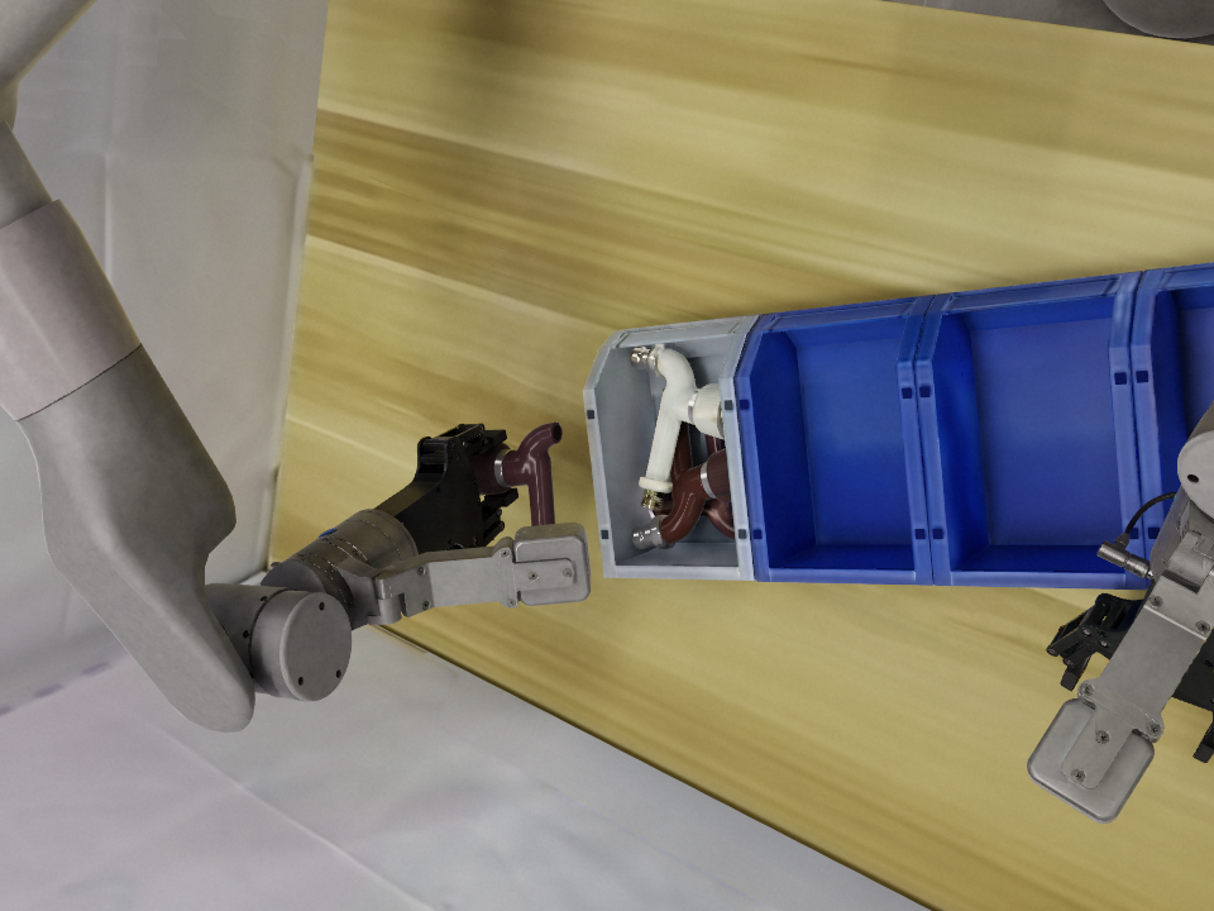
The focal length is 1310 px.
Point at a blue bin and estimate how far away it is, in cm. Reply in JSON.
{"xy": [1005, 454], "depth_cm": 84.9}
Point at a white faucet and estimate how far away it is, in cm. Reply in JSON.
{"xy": [684, 396], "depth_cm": 93.4}
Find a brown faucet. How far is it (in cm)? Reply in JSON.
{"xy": [691, 495], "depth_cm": 94.1}
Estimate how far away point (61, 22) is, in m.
0.61
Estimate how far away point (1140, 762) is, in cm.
57.1
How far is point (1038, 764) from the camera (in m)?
0.58
